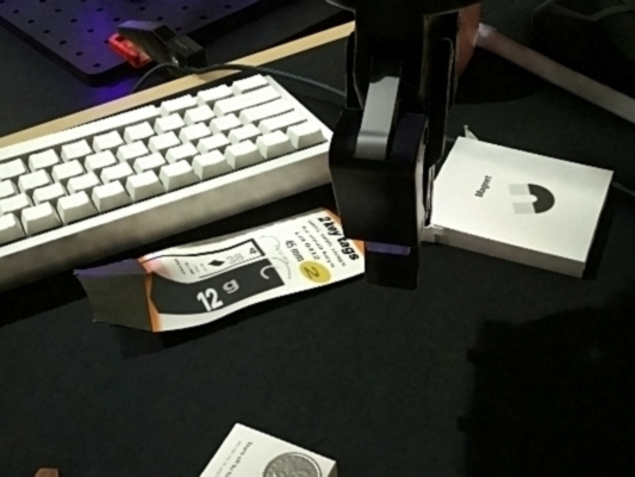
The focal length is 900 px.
<question>What is the depth value of the white keyboard at [153, 196] (cm)?</question>
<answer>49.6</answer>
<question>the camera and the white box at [253, 451] more than 19 centimeters apart? Answer yes or no.</question>
<answer>Yes.</answer>
<question>How distant is point [481, 426] from the white box at [253, 451] (cm)?</question>
<answer>10.3</answer>
<question>Looking at this photo, is the dark cable at [144, 78] or point [405, 409] farther from where the picture was taken?</question>
<answer>dark cable at [144, 78]</answer>
<question>What's the distance from my viewpoint to point [598, 191] (cm)?</question>
<answer>50.5</answer>
<question>How far does the camera sit from point [344, 476] (cm)?</question>
<answer>38.7</answer>
<question>Would you say point [425, 187] or point [593, 210] is farther from the camera?</question>
<answer>point [593, 210]</answer>
